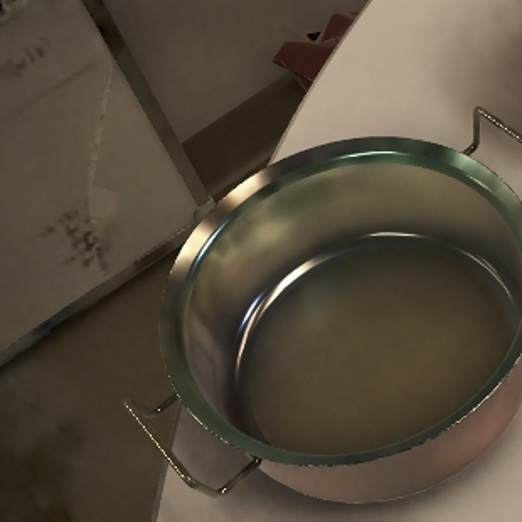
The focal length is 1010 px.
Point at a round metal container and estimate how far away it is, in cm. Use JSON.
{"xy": [319, 273], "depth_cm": 30.7}
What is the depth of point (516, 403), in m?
0.259
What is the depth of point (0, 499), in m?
1.140
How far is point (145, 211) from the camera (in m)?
1.243
